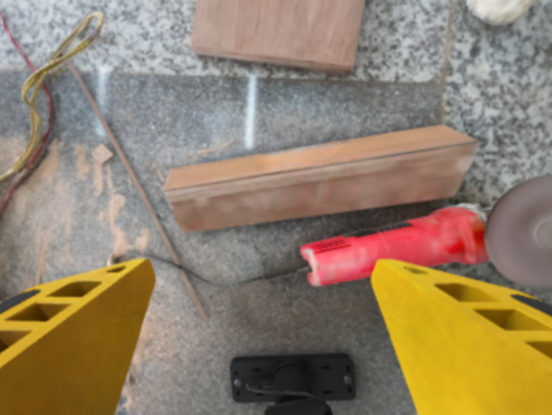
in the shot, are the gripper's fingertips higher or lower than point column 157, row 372 Higher
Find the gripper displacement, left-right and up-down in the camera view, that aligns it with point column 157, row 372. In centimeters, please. Left 16.7 cm, then down 38.5 cm
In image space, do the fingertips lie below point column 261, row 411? No
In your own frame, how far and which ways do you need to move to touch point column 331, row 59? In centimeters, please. Right 11.0 cm, then up 8.7 cm, then forward 34.0 cm
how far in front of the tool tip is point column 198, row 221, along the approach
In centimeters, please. 21.8 cm
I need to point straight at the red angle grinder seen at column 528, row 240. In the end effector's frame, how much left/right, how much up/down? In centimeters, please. Right 30.4 cm, then down 8.9 cm
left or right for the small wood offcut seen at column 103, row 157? Left
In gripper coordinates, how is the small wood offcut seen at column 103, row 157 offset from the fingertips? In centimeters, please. Left 26.2 cm, then down 5.5 cm, then forward 29.8 cm
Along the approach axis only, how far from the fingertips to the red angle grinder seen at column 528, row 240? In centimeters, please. 13.7 cm
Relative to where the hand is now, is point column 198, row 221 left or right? Left
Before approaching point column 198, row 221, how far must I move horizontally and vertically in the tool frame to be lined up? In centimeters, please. Left 8.7 cm, then down 12.8 cm
